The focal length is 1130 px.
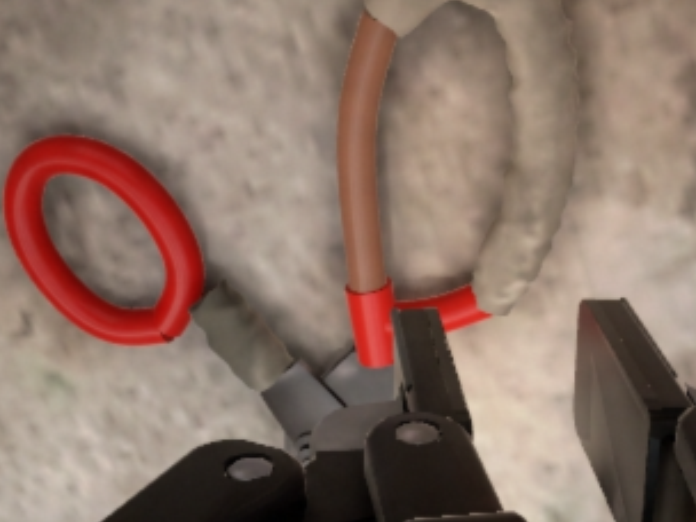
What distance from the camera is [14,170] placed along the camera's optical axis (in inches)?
10.19

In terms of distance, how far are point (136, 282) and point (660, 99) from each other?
128 millimetres

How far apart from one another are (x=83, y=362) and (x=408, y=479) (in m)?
0.184

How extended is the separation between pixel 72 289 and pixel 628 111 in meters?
0.134

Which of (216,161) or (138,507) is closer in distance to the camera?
(138,507)

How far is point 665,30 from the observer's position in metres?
0.226

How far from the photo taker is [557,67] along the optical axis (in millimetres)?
222

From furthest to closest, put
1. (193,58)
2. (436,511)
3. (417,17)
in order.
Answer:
(193,58) > (417,17) > (436,511)

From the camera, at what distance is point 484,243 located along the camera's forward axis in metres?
0.243

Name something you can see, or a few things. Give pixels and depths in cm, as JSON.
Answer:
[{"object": "scissors", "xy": [511, 232], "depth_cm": 23.6}]

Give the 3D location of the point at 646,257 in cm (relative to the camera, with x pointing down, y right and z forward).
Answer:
(-0.1, 6.5, 24.6)

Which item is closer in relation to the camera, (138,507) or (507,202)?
(138,507)

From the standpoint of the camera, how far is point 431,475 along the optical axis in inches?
4.54

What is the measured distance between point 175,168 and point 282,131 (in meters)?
0.028

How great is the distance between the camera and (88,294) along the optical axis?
0.889 feet

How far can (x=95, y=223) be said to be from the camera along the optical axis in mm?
268

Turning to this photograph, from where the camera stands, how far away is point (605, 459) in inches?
6.07

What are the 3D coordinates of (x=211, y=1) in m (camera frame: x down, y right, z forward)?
(-0.056, -0.029, 0.243)
